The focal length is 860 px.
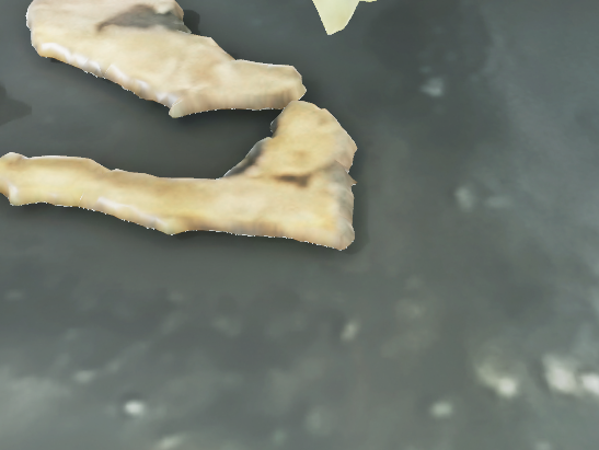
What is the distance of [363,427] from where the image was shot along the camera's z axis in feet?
0.62

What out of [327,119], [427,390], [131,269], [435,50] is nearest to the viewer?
[427,390]

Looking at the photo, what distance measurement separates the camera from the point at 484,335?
204mm

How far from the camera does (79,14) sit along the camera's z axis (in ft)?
0.91

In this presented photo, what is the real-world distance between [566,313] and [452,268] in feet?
0.10

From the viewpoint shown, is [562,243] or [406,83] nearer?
[562,243]

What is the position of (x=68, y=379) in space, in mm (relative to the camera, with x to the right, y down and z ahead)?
(-53, 35, 199)

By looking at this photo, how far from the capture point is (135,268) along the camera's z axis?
219mm

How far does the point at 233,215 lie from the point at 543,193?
83 mm

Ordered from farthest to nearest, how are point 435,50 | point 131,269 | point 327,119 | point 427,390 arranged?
point 435,50
point 327,119
point 131,269
point 427,390

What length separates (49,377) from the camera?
20.0 centimetres

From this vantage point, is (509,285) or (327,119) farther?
(327,119)

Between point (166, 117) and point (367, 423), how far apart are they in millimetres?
113

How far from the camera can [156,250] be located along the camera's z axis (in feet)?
0.73

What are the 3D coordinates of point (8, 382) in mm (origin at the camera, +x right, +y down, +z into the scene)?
(-67, 36, 199)

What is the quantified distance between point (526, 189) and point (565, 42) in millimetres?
67

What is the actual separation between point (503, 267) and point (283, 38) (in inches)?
4.28

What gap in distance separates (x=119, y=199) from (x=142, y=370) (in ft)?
0.16

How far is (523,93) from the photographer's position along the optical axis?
0.26 metres

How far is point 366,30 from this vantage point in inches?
11.00

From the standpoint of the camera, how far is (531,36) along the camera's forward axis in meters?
0.28

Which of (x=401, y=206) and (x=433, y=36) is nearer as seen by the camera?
(x=401, y=206)

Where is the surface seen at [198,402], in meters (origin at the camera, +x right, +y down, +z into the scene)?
(-0.023, 0.040, 0.194)
